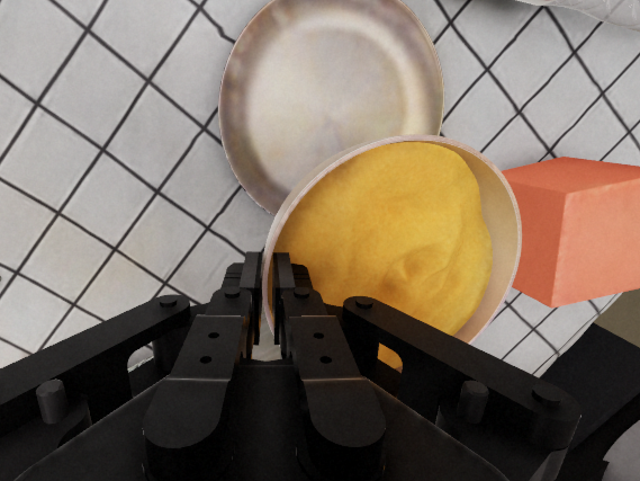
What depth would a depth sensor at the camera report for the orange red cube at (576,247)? 9.0 in
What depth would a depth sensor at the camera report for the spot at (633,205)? 9.1 in
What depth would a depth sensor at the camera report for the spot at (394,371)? 4.6 in
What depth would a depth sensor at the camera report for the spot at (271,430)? 2.6 in
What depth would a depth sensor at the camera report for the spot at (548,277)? 9.3 in
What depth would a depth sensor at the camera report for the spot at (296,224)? 6.1 in
